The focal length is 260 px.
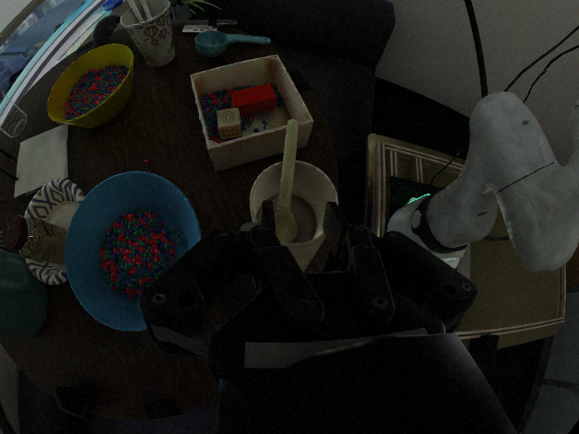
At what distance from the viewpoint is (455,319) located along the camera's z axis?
92mm

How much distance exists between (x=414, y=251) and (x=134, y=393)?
0.36 metres

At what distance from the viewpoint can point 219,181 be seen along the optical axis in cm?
33.1

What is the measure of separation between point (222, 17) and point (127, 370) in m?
1.58

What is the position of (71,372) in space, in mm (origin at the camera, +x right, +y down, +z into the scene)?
(-307, 234, 232)

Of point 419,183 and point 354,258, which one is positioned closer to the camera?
point 354,258

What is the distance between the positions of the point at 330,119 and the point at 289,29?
0.57 metres

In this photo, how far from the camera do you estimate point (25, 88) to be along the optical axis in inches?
20.83

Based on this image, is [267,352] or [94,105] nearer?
[267,352]

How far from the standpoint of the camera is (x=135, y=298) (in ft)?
0.87

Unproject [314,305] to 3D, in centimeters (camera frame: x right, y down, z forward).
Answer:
(0.8, 2.7, 7.6)

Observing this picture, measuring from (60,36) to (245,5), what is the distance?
93.5 cm

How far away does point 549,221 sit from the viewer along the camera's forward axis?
0.19 m

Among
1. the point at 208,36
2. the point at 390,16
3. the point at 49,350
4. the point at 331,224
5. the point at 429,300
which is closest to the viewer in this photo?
the point at 429,300

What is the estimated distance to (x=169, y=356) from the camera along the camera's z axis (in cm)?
26.6

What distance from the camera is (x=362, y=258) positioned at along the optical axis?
0.10m

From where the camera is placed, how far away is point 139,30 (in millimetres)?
278
